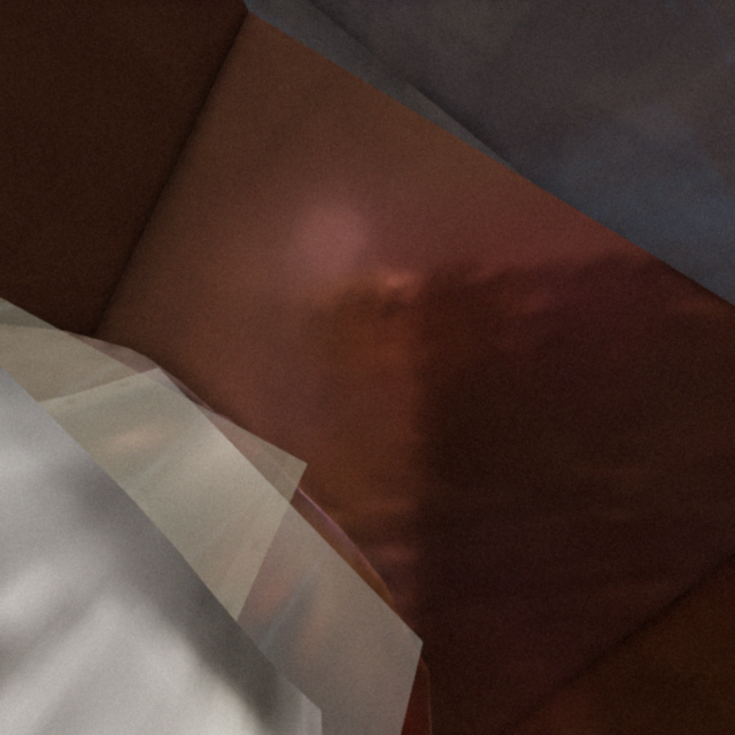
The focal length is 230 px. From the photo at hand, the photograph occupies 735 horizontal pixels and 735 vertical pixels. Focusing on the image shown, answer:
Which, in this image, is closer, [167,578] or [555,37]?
[167,578]

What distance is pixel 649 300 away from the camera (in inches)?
5.65

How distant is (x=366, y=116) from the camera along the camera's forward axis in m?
0.167

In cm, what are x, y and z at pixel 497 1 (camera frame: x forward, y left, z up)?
(29.7, -16.5, 46.4)

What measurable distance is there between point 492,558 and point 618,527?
0.084 metres

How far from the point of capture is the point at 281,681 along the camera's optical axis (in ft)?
0.207

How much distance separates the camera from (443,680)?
187 millimetres

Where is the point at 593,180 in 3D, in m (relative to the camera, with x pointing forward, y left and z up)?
(0.402, -0.388, 0.321)

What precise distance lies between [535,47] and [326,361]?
19.91 inches

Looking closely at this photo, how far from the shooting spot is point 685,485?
0.147 meters

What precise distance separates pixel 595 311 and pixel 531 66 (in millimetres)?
435

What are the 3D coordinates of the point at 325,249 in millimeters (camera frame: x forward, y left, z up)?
(180, 32, 90)

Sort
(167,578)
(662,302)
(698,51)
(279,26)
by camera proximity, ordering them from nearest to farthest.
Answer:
(167,578) → (662,302) → (698,51) → (279,26)

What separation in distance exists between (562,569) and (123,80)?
442mm

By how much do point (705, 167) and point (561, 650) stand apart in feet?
1.870

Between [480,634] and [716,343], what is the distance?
0.252 m

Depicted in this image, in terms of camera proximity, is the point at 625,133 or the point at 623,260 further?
the point at 625,133

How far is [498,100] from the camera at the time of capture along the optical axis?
15.31 inches

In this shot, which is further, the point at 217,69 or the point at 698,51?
the point at 698,51

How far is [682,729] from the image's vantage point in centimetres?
12.3

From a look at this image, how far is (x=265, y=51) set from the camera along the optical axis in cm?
17.8

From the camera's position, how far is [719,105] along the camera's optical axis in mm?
258

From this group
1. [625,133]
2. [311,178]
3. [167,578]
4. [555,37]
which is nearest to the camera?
[167,578]
